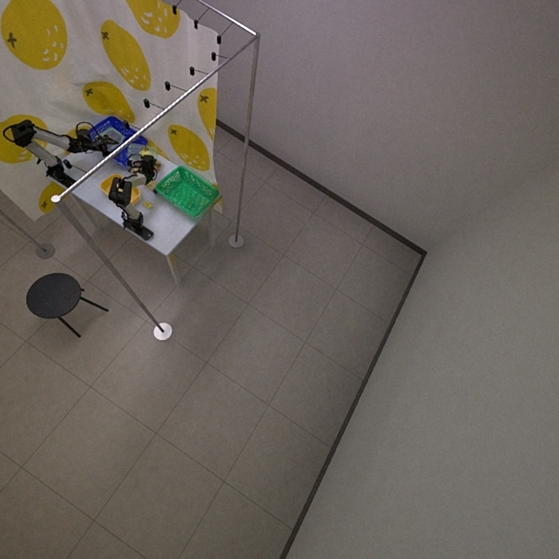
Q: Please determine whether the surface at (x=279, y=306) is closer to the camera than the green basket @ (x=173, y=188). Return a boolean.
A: false
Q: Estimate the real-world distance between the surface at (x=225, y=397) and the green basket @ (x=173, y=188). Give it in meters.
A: 1.61
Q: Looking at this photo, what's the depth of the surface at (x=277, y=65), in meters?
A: 2.50
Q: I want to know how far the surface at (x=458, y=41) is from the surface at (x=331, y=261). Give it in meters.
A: 1.82
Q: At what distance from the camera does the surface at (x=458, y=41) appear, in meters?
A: 1.79
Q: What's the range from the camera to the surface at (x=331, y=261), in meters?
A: 3.06
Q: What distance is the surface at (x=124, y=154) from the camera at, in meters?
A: 2.20
